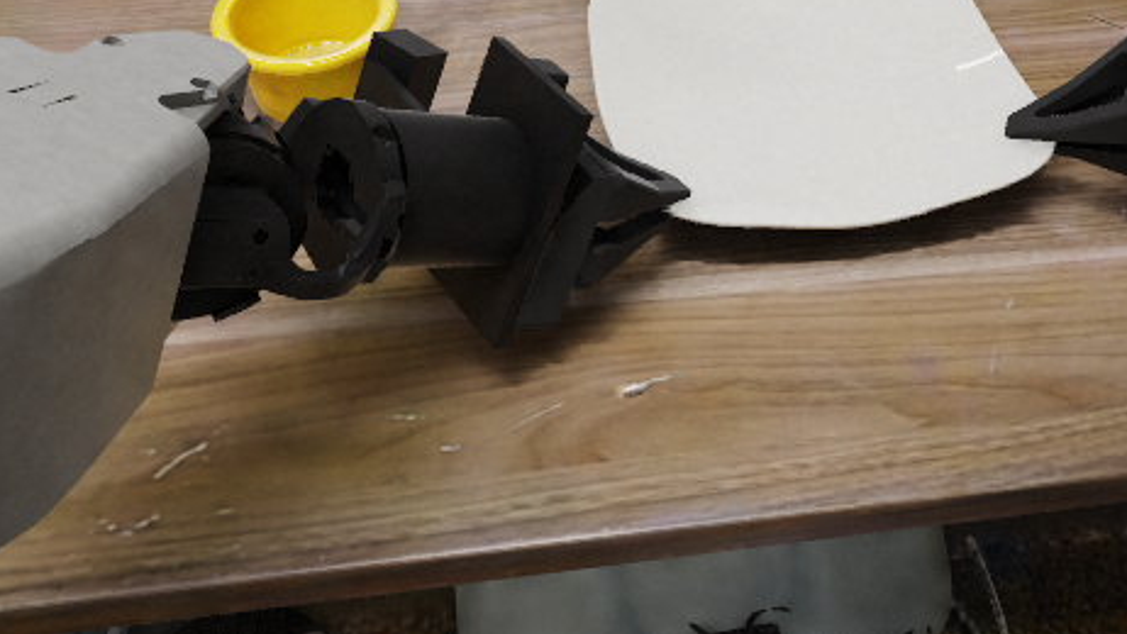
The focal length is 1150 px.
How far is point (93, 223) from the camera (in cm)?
25.0
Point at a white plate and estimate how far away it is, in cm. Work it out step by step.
Location: (718, 59)
Edges: (600, 113), (1014, 68)
Apparent size = √((1014 − 600)² + (113 − 68)²) = 416 px
True size ≈ 21.2 cm
Depth = focal length × true size / apparent size = 1150 × 21.2 / 416 = 58.6 cm
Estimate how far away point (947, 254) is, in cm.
53.0
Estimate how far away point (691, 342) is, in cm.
48.9
